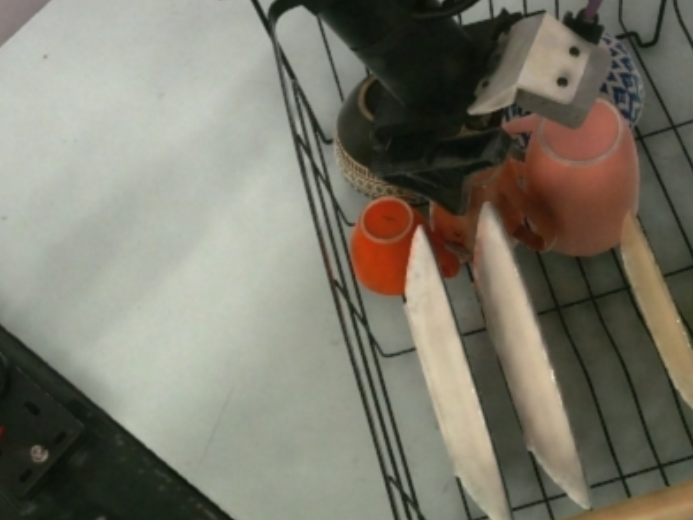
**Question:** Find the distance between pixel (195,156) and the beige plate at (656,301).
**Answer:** 438 mm

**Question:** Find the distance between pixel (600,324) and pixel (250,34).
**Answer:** 415 mm

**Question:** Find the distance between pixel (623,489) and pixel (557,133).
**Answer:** 244 mm

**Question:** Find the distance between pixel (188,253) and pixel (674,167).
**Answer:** 390 mm

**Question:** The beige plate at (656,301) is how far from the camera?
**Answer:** 625 mm

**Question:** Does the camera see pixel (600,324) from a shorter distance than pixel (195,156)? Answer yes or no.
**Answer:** yes

